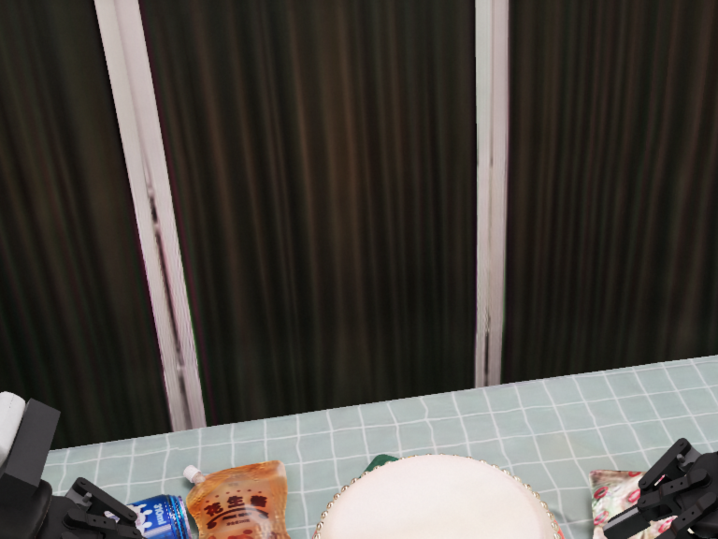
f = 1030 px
[request] the surface at (477, 0) further than 3 m from cam
True or false?
[reply] false
[request] How far is the surface at (590, 158) away from the surface at (477, 0) in meters? A rough figure will do. Just the number.
[reply] 0.3
[request] Ranking the surface at (565, 501) and the surface at (122, 381) by distance from the camera, which comes out farther?
[reply] surface at (122, 381)
[request] Could you work out the distance between the surface at (377, 429) and the surface at (122, 381) in meters? A rough figure will do. Just the number.
[reply] 0.5
[request] Which of the surface at (204, 537) and the surface at (561, 340) is at the greater distance from the camera?
[reply] surface at (561, 340)
[request] If I'm looking through this camera, how far away is the surface at (377, 429) in meters? A rough figure will do. Just the number.
[reply] 1.2
[request] Along the viewing direction, how far away is the surface at (590, 158) in meters? A rough figure will do. Just the number.
[reply] 1.4
[request] What's the as-the-crow-flies distance from the surface at (561, 340) to the surface at (565, 501) in meters? A rough figure will do. Just the number.
[reply] 0.5
